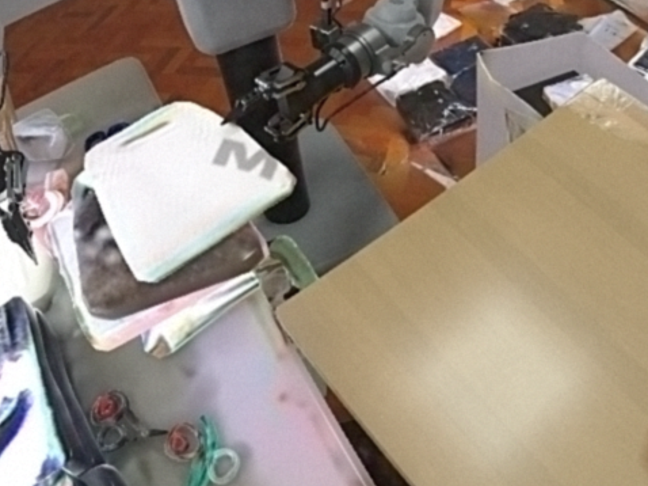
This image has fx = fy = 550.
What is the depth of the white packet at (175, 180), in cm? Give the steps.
Actual size ≈ 19.5 cm
Opposite edges: (108, 225), (246, 134)
Apparent size = sqrt((246 - 108)^2 + (225 - 134)^2) = 165 px
Depth = focal length * actual size / apparent size = 550 * 19.5 / 165 = 65.0 cm
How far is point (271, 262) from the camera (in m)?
1.050
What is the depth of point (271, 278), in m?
0.995
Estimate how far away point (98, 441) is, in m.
0.568
